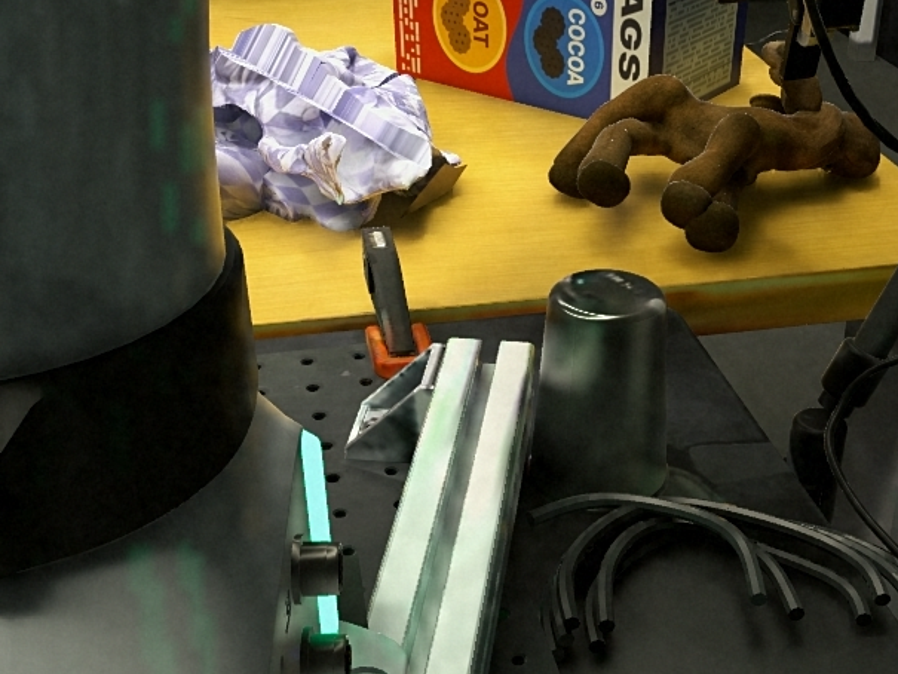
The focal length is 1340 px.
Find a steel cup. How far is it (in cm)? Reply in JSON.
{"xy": [612, 383], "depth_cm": 55.4}
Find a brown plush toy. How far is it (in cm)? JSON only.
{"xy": [824, 135], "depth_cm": 87.8}
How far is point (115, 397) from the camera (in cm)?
27.3
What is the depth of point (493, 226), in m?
0.849
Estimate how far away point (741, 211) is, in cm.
88.2
